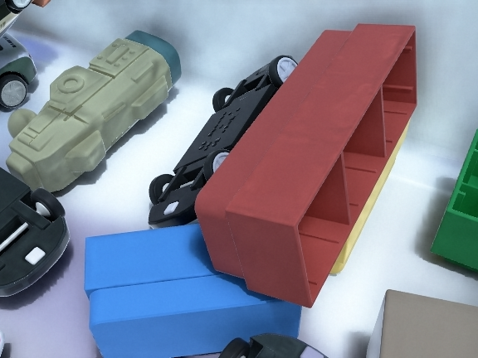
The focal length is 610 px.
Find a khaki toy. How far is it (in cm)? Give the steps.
Position in the image: (119, 79)
Edge pixels: (61, 72), (117, 140)
Size in pixels = sqrt((117 - 61)**2 + (140 - 72)**2) = 88 px
Real size ~ 2.5 cm
Distance from the camera = focal length * real size / size in pixels = 610 * 2.5 / 88 = 17.3 cm
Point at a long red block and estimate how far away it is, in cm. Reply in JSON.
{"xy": [314, 179], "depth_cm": 10.7}
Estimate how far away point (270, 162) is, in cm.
11.3
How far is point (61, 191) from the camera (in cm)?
17.2
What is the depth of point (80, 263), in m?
0.16
